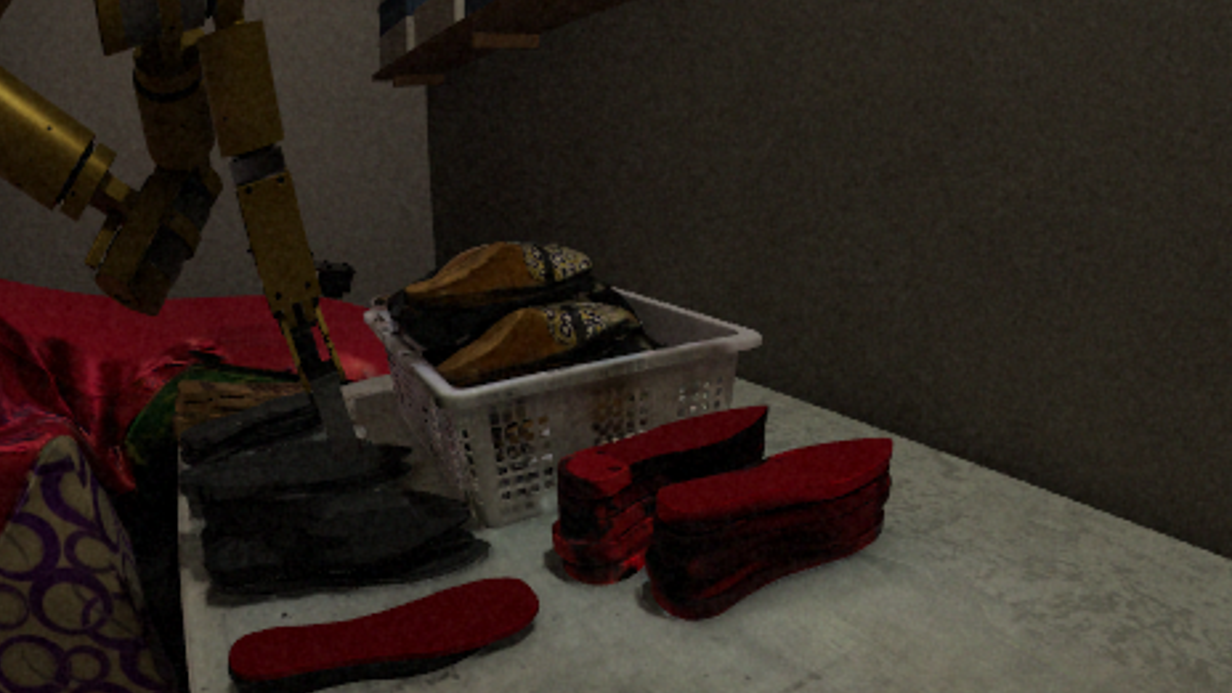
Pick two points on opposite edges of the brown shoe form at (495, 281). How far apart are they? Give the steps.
Real size ~ 6.9 cm
Opposite edges: (483, 247), (508, 313)
Apparent size = sqrt((508 - 483)**2 + (313 - 247)**2) = 71 px
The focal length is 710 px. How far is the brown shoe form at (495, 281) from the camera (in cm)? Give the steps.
Depth = focal length * real size / apparent size = 710 * 6.9 / 71 = 69.0 cm
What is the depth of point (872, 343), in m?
0.850
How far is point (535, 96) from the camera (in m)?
1.404
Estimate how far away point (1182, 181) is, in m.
0.506
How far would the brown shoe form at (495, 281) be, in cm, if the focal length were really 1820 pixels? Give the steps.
Depth = focal length * real size / apparent size = 1820 * 6.9 / 71 = 176.9 cm
